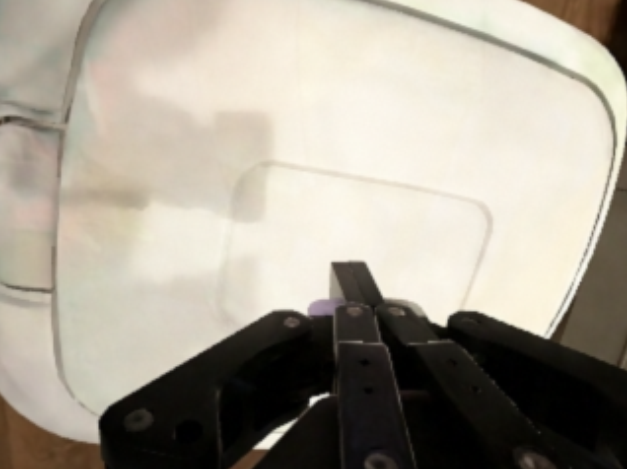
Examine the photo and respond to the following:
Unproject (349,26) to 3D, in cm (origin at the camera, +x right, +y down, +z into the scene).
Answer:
(1.7, -10.0, 21.1)

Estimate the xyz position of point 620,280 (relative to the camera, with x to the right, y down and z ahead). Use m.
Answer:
(0.597, 0.089, 0.915)

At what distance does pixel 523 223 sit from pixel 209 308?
0.194m

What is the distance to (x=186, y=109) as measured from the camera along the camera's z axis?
19.8 centimetres

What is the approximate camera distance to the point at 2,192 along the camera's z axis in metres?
0.203

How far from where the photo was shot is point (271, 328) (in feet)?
0.387

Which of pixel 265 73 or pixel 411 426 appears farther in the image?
pixel 265 73

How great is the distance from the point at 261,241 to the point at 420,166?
0.095 meters

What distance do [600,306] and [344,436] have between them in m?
1.056

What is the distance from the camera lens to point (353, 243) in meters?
0.247

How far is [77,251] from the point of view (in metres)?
0.214

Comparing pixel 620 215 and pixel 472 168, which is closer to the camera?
pixel 472 168

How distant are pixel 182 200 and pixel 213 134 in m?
0.035

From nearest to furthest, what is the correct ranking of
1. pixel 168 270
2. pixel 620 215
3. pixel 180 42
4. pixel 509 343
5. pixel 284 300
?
pixel 509 343
pixel 180 42
pixel 168 270
pixel 284 300
pixel 620 215

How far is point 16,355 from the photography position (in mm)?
235

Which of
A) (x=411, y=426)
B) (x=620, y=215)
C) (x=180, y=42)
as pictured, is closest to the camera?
(x=411, y=426)

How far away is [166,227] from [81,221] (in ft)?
0.133

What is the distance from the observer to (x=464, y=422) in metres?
0.085

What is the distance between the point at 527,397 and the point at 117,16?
0.206 metres

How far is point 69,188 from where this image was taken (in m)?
0.203

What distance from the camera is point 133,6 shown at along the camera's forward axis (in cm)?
18.3

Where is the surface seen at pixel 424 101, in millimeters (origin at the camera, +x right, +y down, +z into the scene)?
(57, -70, 233)

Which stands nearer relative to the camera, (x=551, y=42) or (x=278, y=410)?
(x=278, y=410)
